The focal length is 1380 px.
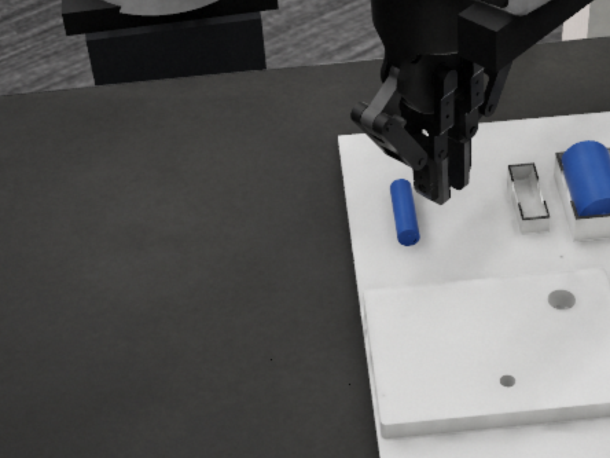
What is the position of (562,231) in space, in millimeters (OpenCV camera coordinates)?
(168, 2, 893)

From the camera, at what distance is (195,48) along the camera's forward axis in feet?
3.663

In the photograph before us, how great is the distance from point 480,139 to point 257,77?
0.185m

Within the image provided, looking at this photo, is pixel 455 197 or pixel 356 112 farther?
pixel 455 197

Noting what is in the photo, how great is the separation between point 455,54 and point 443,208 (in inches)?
6.14

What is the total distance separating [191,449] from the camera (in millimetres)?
794

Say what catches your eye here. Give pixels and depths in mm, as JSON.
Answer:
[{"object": "blue rod", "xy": [405, 205], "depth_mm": 899}, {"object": "thick blue cylinder", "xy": [601, 184], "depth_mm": 874}]

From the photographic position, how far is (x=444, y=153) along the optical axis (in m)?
0.820

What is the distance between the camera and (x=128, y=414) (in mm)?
815

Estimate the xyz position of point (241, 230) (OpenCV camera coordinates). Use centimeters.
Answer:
(-4.3, 0.1, 92.4)

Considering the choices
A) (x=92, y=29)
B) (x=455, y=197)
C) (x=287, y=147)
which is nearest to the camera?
(x=455, y=197)

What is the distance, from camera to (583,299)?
0.830 meters

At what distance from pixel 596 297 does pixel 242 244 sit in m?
0.236

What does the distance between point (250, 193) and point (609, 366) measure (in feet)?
0.936

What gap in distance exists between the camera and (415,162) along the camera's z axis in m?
0.804

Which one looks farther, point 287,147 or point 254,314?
point 287,147

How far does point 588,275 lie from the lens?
844mm

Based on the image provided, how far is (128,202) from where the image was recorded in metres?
0.951
